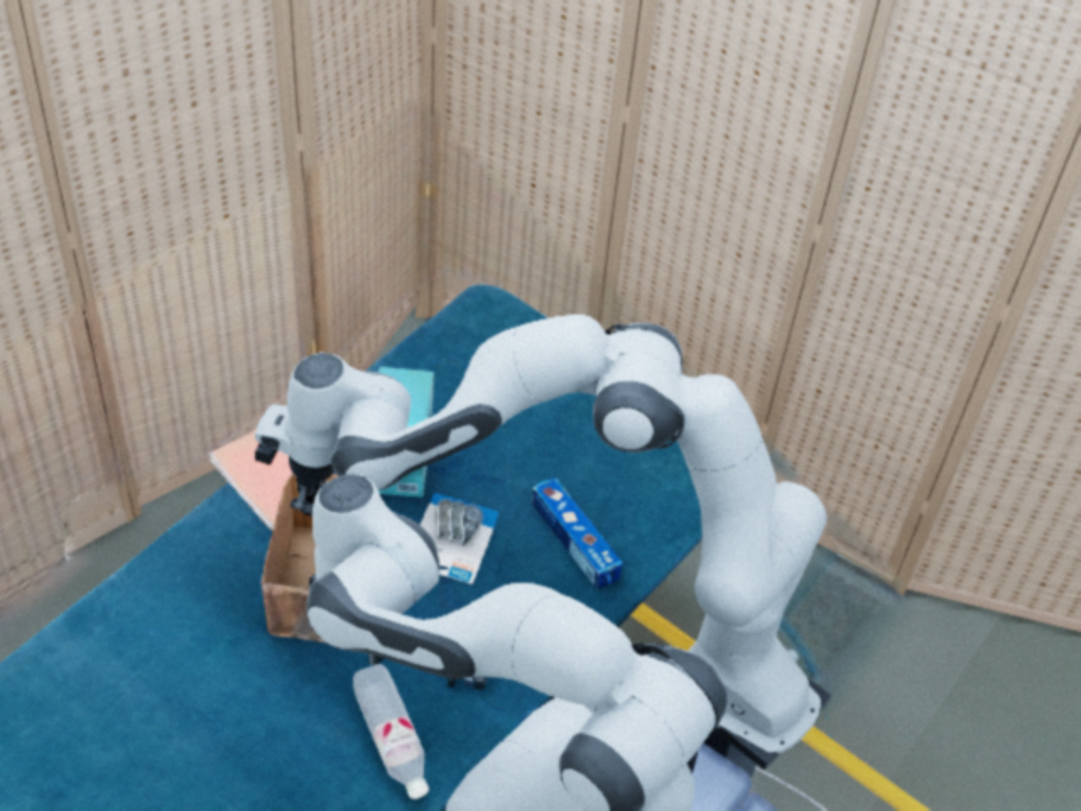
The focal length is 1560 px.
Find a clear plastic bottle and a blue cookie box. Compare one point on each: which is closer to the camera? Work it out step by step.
Clear plastic bottle: at (385, 712), depth: about 239.9 cm
Blue cookie box: at (573, 521), depth: about 266.5 cm
Compare the depths: 239.9 < 266.5
Answer: clear plastic bottle
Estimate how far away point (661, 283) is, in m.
3.431
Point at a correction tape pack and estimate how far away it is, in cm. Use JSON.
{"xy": [460, 551], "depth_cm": 267.1}
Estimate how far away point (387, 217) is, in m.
3.608
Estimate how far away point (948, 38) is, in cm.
256.4
